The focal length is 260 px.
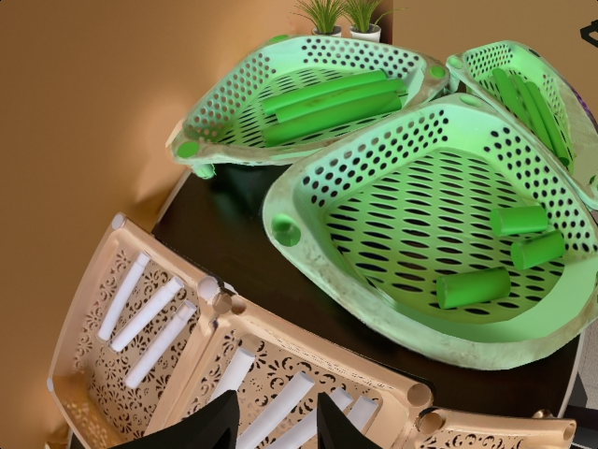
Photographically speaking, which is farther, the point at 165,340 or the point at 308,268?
the point at 165,340

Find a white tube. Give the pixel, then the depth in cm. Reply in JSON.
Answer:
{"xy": [134, 373], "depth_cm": 21.3}

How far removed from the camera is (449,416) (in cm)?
12.9

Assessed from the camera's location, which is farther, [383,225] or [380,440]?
[383,225]

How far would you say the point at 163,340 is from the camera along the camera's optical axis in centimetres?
22.7

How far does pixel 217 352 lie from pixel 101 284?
0.19 meters

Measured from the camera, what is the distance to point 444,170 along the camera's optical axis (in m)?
0.27

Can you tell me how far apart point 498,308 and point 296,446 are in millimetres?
232

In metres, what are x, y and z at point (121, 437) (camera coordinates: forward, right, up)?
(0.191, -0.227, -0.273)

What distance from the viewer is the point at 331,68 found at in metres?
0.38

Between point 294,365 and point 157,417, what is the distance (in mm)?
143

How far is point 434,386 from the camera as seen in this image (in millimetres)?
143

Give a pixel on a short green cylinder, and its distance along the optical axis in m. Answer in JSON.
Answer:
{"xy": [489, 288], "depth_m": 0.186}

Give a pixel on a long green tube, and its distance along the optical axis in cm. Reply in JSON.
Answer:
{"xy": [372, 108], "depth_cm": 30.2}

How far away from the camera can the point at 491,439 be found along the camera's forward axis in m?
0.14

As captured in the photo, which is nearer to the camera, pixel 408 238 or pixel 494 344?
pixel 494 344

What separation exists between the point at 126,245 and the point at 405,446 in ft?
1.20

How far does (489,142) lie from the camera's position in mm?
248

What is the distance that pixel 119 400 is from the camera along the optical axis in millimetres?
216

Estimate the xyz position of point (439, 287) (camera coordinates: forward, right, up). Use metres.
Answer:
(0.208, 0.130, -0.058)
